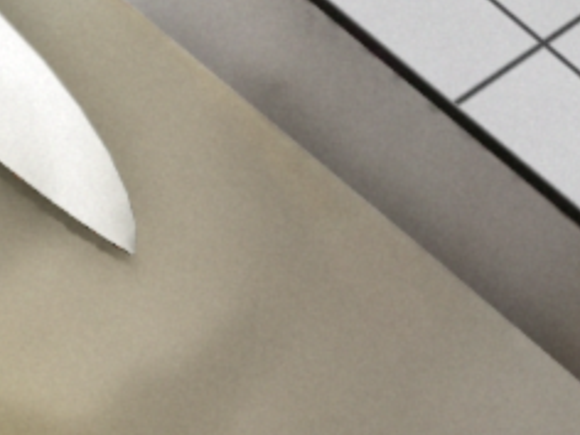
Looking through the camera, pixel (433, 192) is about 21.7 centimeters away.
Looking through the camera, pixel (92, 173) is about 19.0 centimeters away.
Looking through the camera, pixel (399, 384) is about 17.9 centimeters away.
Looking through the camera, pixel (97, 330) is about 17.8 centimeters away.
Looking through the camera, pixel (468, 269) is about 20.9 centimeters away.
Looking through the camera, pixel (47, 249) is about 18.5 centimeters away.
